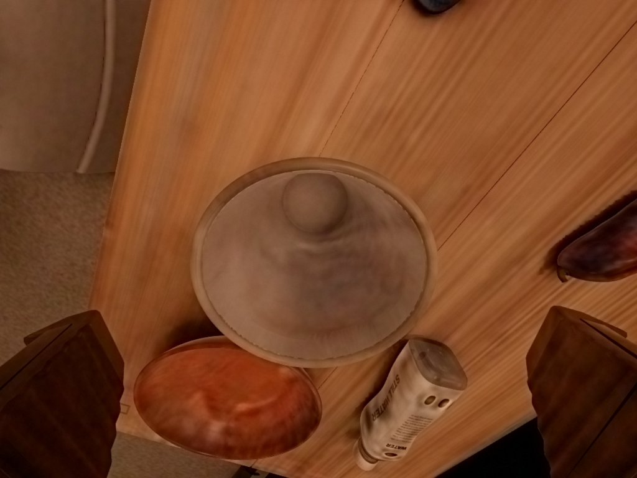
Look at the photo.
| the white printed water bottle at x=395, y=412 camera depth (centimeters) | 27.8 |
| spatial distance the dark vegetable at x=609, y=259 to the orange bowl at x=282, y=400 (centimeters) | 37.6 |
| the surface at x=259, y=228-the dark vegetable at x=609, y=259 closer to camera | surface at x=259, y=228 |
| deeper object, the orange bowl at x=282, y=400 vs the whitish cup at x=285, y=242 | orange bowl |
